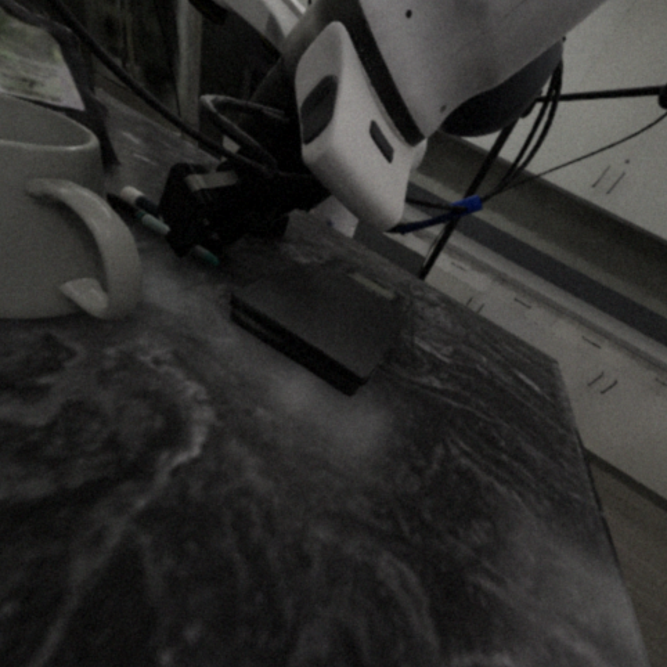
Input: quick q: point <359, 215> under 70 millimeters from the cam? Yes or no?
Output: No
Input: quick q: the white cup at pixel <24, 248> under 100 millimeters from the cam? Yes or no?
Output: No
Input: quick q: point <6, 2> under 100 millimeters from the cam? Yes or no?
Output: No
